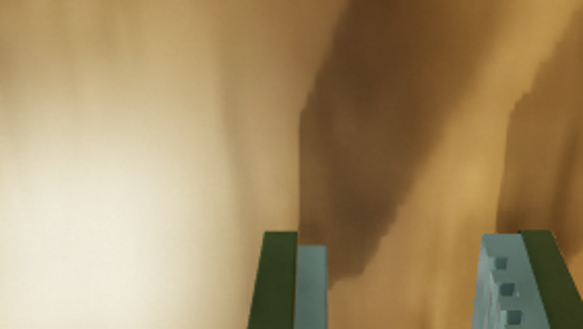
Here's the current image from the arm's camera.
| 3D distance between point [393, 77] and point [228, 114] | 2cm |
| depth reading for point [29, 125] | 10cm |
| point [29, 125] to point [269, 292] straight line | 3cm |
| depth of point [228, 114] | 10cm |
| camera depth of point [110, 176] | 10cm |
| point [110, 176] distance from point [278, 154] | 2cm |
